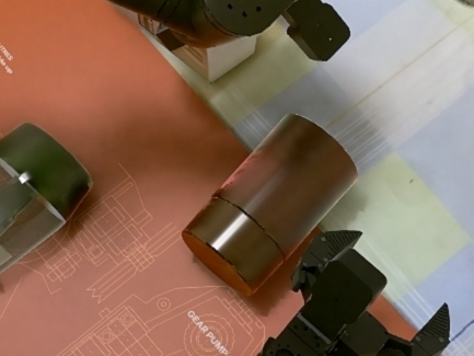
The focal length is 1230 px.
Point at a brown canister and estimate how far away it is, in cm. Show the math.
Pixel: (298, 172)
Opposite edges: (210, 269), (332, 136)
Size in pixels = sqrt((332 - 210)^2 + (269 - 136)^2) = 180 px
Actual size: about 19.8 cm
Distance from the camera = focal length * actual size / size in pixels = 1230 * 19.8 / 180 = 135.3 cm
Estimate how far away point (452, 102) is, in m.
1.487
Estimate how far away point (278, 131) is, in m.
1.357
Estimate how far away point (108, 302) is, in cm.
136.7
